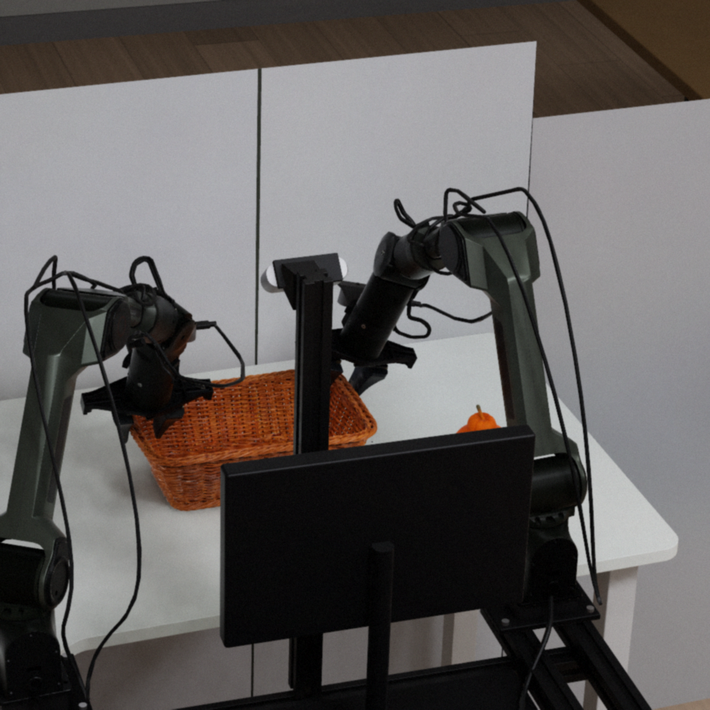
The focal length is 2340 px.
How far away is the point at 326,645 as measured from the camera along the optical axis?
3.566 meters

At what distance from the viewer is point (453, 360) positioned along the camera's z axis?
3320 millimetres

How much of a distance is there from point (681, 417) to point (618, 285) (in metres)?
0.276

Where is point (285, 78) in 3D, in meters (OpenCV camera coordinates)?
(-0.093, -0.367, 3.110)

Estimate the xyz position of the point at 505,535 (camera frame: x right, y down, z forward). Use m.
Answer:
(0.157, 0.189, 2.453)

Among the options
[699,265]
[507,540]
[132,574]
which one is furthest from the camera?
[699,265]

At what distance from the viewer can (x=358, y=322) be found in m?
2.955

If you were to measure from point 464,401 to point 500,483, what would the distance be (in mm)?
801

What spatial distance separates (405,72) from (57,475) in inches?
38.26

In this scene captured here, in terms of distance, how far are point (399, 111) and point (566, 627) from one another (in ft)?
2.758

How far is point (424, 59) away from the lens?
10.392 ft

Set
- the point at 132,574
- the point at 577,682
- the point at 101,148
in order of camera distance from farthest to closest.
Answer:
the point at 577,682
the point at 101,148
the point at 132,574

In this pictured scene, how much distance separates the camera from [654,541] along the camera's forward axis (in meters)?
2.917

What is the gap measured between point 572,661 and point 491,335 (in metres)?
0.817

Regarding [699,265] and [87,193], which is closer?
[87,193]

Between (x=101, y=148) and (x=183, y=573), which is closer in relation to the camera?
(x=183, y=573)

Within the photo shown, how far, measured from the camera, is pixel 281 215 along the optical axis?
3.202 m

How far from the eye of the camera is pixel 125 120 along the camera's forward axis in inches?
120.44

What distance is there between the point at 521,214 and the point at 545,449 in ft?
0.899

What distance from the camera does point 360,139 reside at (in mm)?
3190

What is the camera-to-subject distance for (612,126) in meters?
3.319

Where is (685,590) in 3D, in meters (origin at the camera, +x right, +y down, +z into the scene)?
(0.531, 0.379, 3.762)

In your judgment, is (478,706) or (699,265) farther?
(699,265)
